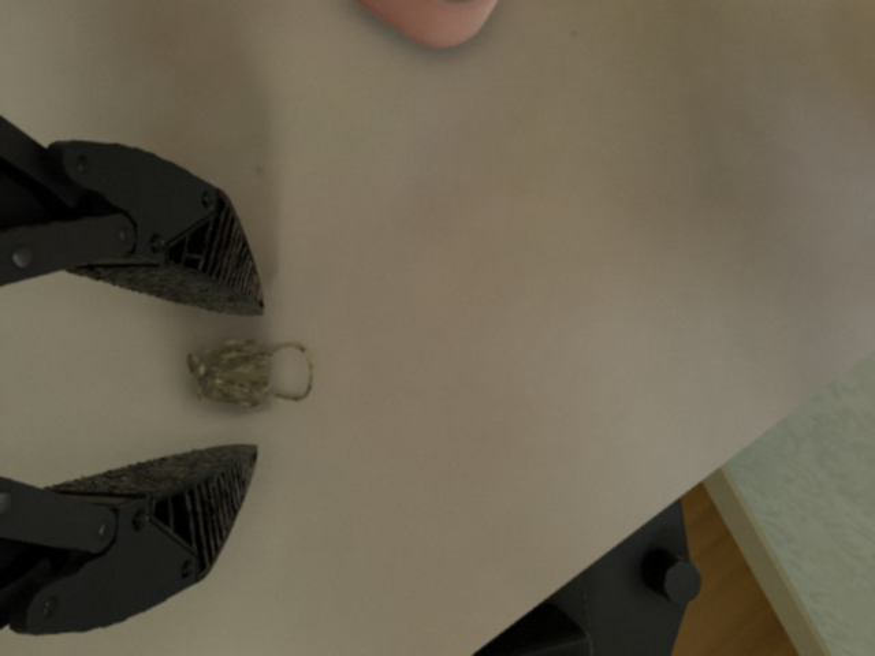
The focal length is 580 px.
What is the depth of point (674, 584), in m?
0.680
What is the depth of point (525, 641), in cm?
58.7
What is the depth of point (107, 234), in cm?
11.2
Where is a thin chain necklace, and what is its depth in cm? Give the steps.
Position in the image: (244, 390)
Opposite edges: (194, 376), (314, 368)
Span in the image = √((314 - 194)² + (376 - 368)²) = 120 px
Physical span ≈ 4.2 cm
Depth = focal length × physical span / span in the image = 580 × 4.2 / 120 = 20.3 cm
